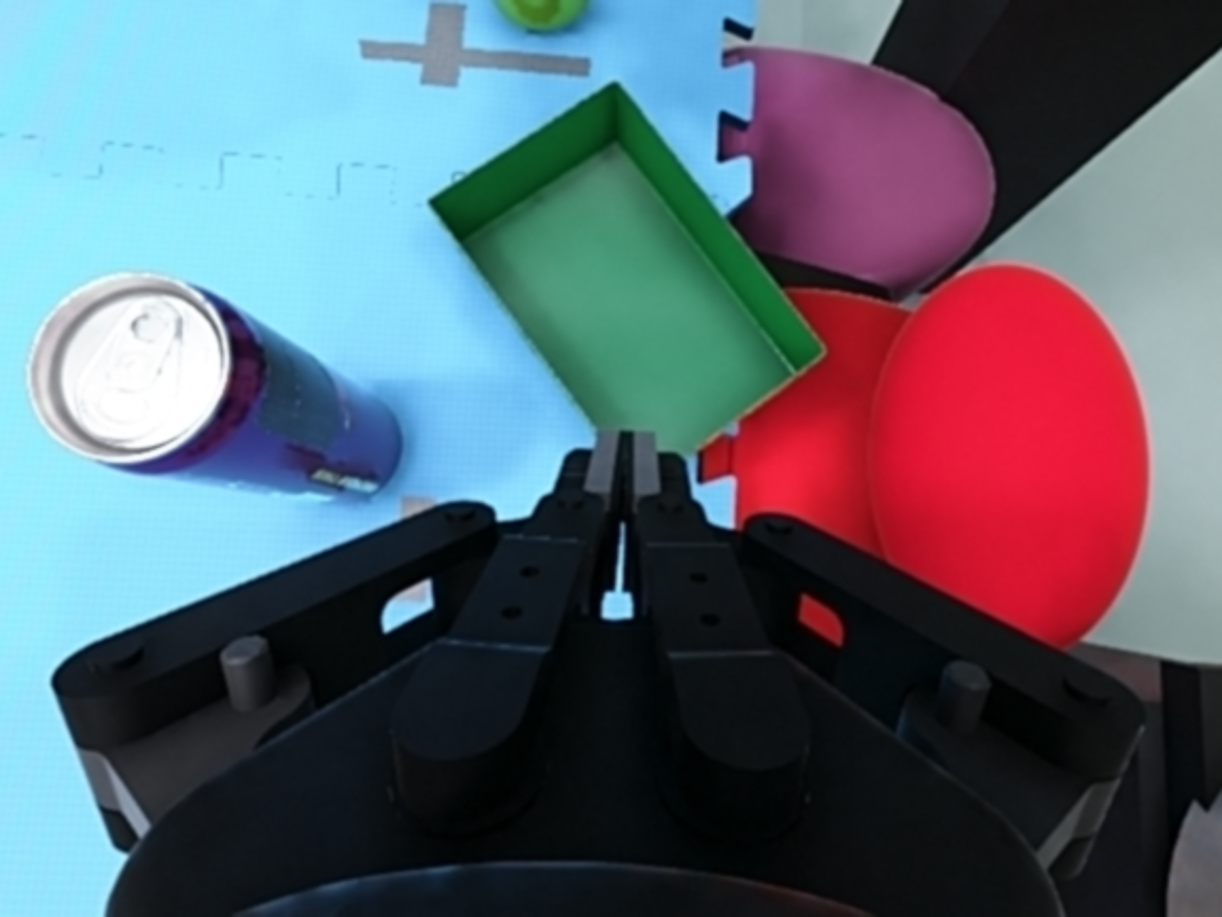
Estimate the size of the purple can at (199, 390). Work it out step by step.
True size: about 13.7 cm
Opposite edges: (34, 340), (403, 453)
Apparent size = sqrt((403 - 34)^2 + (453 - 340)^2) = 386 px
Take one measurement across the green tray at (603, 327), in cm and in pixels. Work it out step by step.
True size: about 16.8 cm
Opposite edges: (519, 138), (733, 424)
Apparent size = sqrt((733 - 519)^2 + (424 - 138)^2) = 357 px
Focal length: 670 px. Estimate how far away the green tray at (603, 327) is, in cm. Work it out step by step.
Distance = focal length * true size / apparent size = 670 * 16.8 / 357 = 31.5 cm
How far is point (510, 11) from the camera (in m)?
0.346
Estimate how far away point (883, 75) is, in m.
0.451
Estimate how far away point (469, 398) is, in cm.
33.1
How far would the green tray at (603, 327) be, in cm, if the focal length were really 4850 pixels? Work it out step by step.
Distance = focal length * true size / apparent size = 4850 * 16.8 / 357 = 228.2 cm
